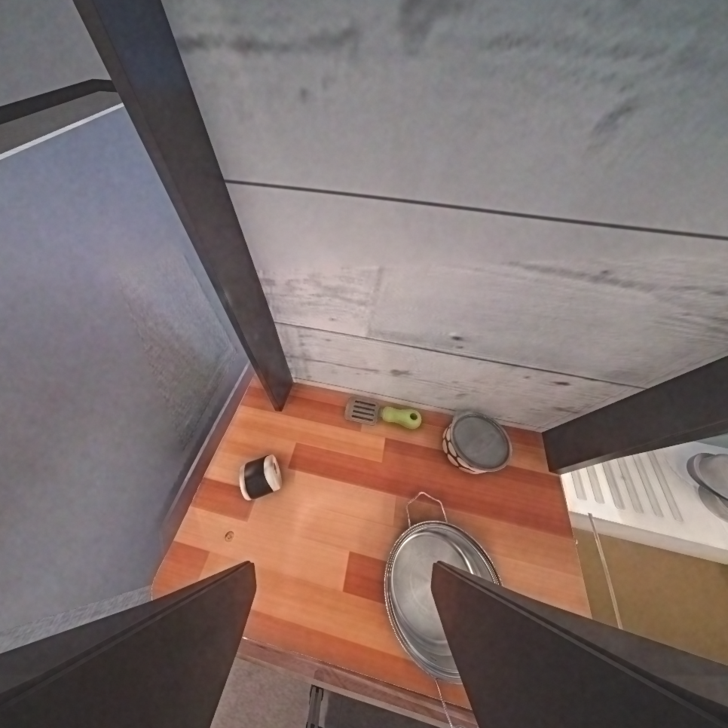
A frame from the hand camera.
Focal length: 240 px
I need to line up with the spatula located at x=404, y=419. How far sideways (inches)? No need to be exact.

3 in right

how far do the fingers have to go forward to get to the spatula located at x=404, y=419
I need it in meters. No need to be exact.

0.20 m

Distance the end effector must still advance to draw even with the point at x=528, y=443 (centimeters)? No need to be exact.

20 cm

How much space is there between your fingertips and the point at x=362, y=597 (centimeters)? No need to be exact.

20 cm

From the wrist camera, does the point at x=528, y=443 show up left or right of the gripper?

Right

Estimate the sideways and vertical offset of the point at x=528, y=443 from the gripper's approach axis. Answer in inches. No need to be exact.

9 in right / 3 in down

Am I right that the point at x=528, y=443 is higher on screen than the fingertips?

Yes

